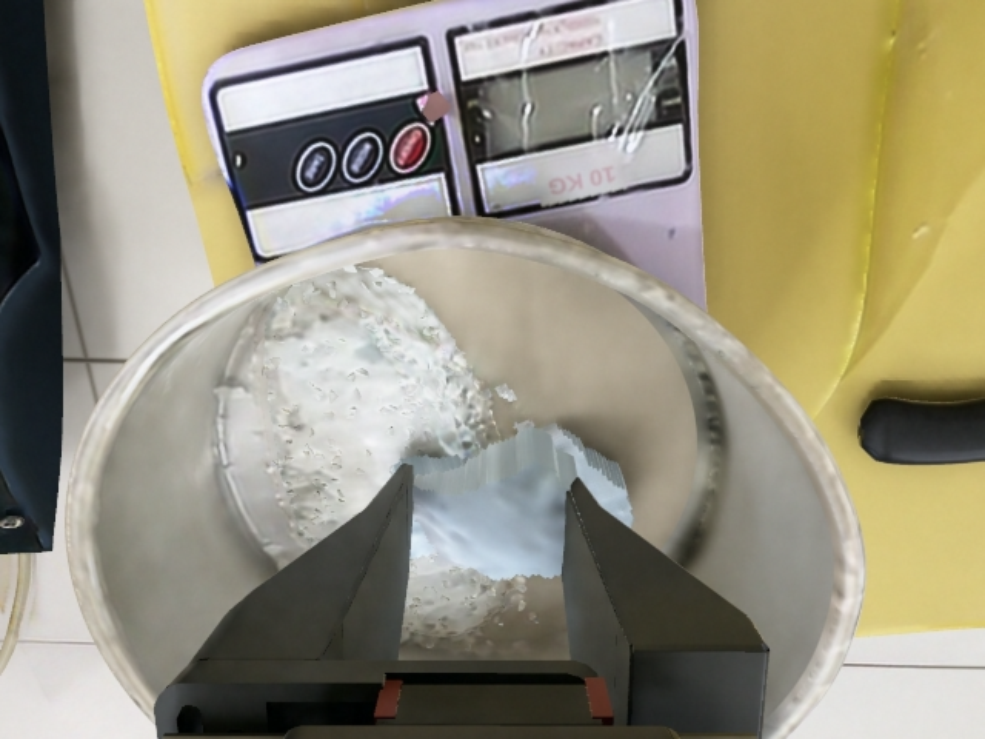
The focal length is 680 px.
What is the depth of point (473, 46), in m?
0.21
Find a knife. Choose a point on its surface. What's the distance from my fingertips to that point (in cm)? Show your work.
Where the fingertips would meet: at (487, 513), depth ≈ 17.8 cm
Knife: at (939, 430), depth ≈ 26.6 cm
Ahead = object depth - fingertip depth = 26.6 - 17.8 = 8.8 cm
Right of the fingertips ≈ 17.5 cm
Down from the fingertips ≈ -1.4 cm
Straight-line distance = √(ahead² + right² + down²) = √(8.8² + 17.5² + (-1.4)²) = 19.6 cm
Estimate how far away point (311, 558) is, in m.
0.13
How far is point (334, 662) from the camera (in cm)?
9.7
